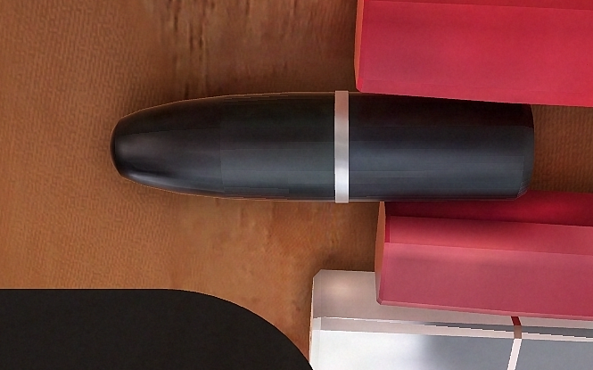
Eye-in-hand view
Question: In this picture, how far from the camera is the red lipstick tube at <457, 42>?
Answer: I'd say 12.6 cm.

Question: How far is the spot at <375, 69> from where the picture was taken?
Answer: It's roughly 12.9 cm from the lens.

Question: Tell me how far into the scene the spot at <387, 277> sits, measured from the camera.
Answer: Estimated at 14.8 cm.

